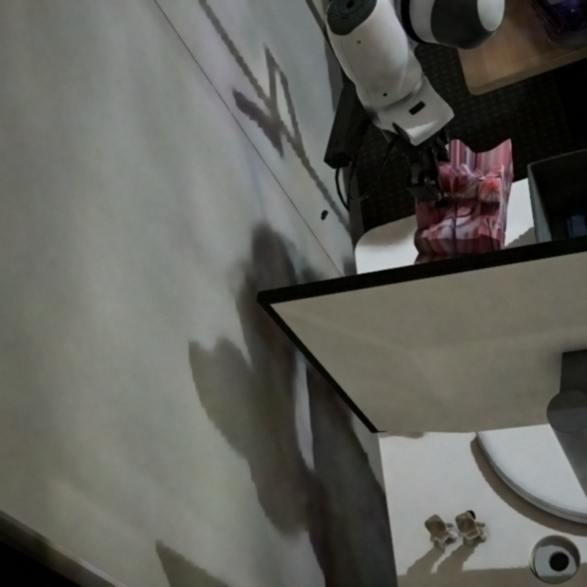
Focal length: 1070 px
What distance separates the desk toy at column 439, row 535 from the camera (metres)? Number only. 1.46
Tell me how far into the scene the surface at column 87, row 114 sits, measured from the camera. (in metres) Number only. 1.46
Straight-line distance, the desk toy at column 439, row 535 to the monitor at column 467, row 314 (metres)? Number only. 0.48
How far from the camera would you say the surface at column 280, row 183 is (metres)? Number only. 2.27
